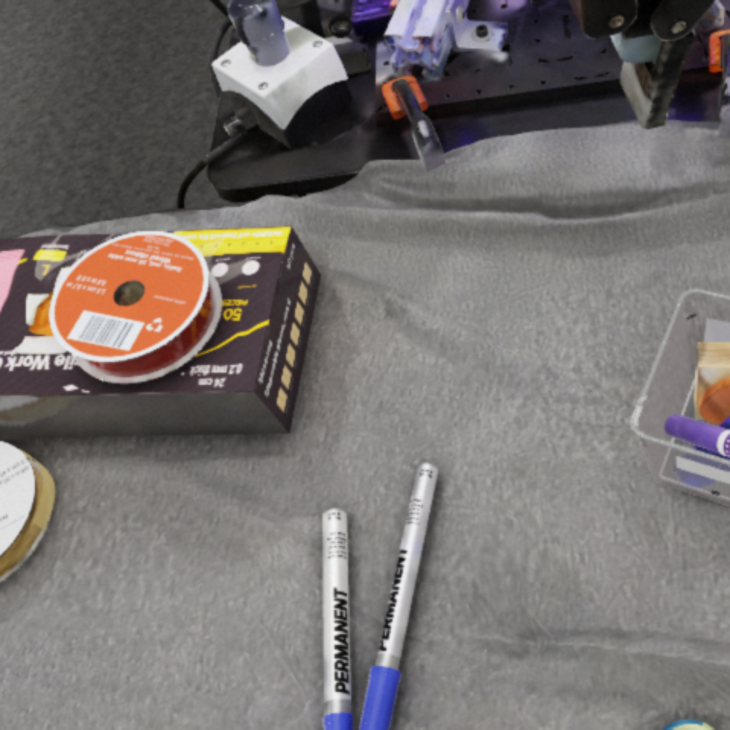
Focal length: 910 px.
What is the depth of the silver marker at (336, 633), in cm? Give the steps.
Actual span ≈ 11.7 cm
Endpoints: (335, 508), (337, 713)
Span in the image = √((337 − 335)² + (713 − 508)²) = 205 px
Depth = focal length × actual span / span in the image = 910 × 11.7 / 205 = 51.9 cm
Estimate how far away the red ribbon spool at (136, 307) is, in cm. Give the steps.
Actual span ≈ 9.6 cm
Endpoints: (64, 347), (208, 269)
Span in the image = √((208 − 64)² + (347 − 269)²) = 164 px
Depth = focal length × actual span / span in the image = 910 × 9.6 / 164 = 53.3 cm
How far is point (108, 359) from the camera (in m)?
0.54
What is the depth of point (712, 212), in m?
0.64
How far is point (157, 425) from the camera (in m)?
0.59
